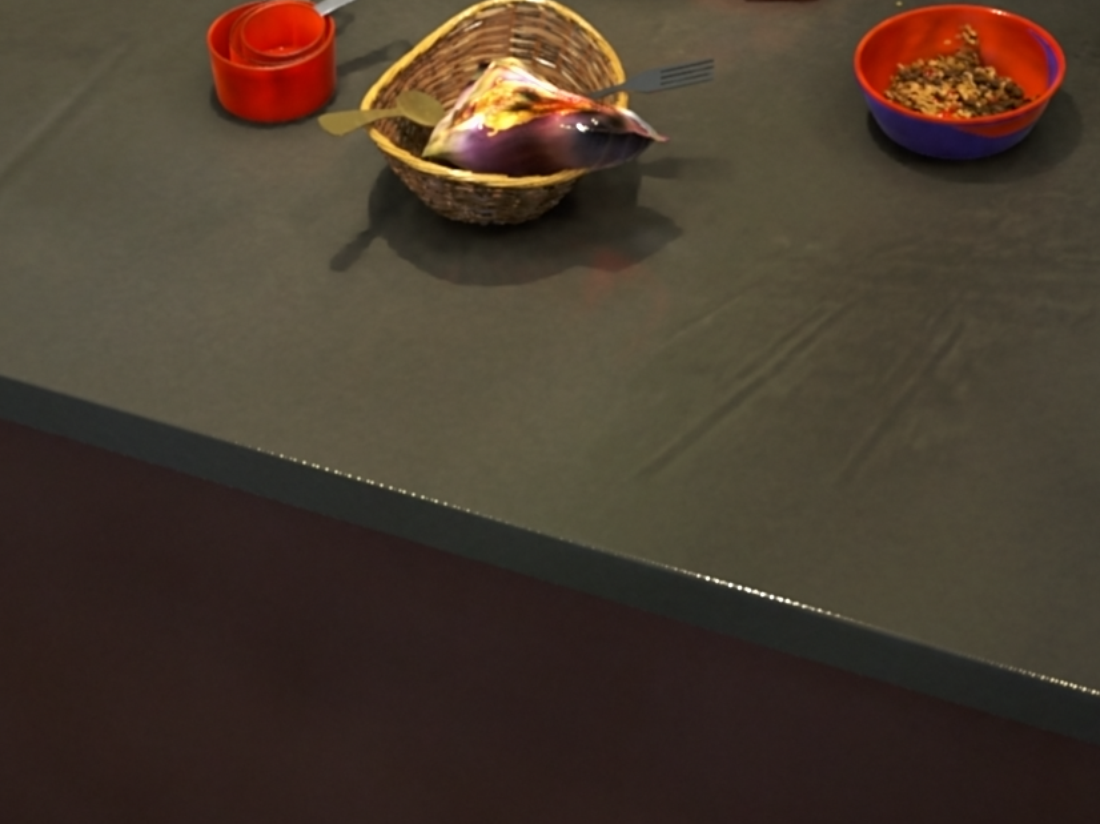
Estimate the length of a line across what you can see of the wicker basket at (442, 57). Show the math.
True span ≈ 14.7 cm
Edges: (389, 69), (601, 37)
Span in the image = √((601 - 389)² + (69 - 37)²) = 214 px
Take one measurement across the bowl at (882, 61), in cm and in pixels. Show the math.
True span ≈ 14.0 cm
Edges: (863, 38), (1055, 91)
Span in the image = √((1055 - 863)² + (91 - 38)²) = 199 px
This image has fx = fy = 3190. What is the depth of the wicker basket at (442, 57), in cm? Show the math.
Distance = focal length × true span / span in the image = 3190 × 14.7 / 214 = 219.1 cm
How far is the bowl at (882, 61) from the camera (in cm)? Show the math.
Distance = focal length × true span / span in the image = 3190 × 14.0 / 199 = 224.4 cm
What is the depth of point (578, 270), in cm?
207.4
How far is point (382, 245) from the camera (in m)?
2.111
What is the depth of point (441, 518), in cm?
191.3
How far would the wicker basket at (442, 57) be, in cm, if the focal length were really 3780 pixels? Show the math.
Distance = focal length × true span / span in the image = 3780 × 14.7 / 214 = 259.7 cm
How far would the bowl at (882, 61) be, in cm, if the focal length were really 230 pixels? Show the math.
Distance = focal length × true span / span in the image = 230 × 14.0 / 199 = 16.2 cm
